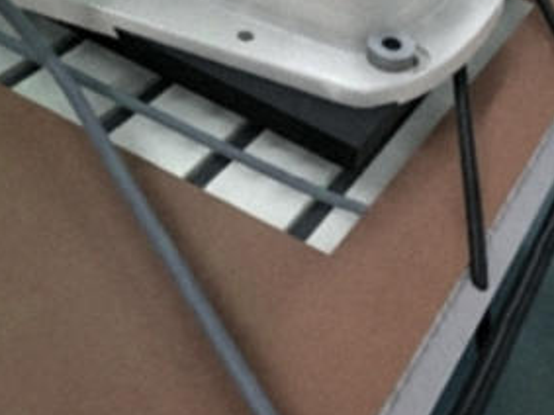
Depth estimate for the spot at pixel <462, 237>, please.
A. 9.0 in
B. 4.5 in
A
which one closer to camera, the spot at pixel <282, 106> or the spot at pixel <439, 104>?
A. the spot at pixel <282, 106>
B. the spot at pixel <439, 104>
A
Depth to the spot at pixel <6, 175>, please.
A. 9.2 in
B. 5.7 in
A
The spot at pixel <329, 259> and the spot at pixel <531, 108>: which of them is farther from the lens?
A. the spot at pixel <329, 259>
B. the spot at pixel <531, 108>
B
